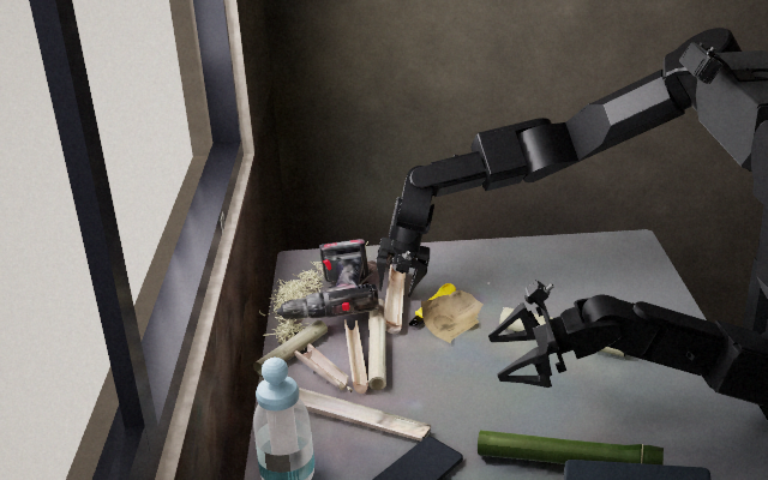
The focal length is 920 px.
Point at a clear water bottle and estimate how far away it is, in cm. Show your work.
Pixel: (273, 442)
Opposite edges: (255, 445), (311, 438)
Span in the image = √((311 − 255)² + (445 − 438)²) = 56 px
Physical span ≈ 8.5 cm
Depth = focal length × physical span / span in the image = 920 × 8.5 / 56 = 139.6 cm
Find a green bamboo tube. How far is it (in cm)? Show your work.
Pixel: (589, 453)
Opposite edges: (477, 443), (663, 459)
Span in the image = √((663 − 477)² + (459 − 443)²) = 187 px
Physical span ≈ 27.9 cm
Depth = focal length × physical span / span in the image = 920 × 27.9 / 187 = 137.3 cm
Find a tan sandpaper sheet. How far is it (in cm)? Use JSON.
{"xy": [453, 316], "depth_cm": 181.9}
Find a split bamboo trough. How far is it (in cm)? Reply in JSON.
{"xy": [393, 295], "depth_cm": 189.5}
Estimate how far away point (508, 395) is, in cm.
160.3
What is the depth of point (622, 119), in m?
1.741
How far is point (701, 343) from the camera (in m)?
1.429
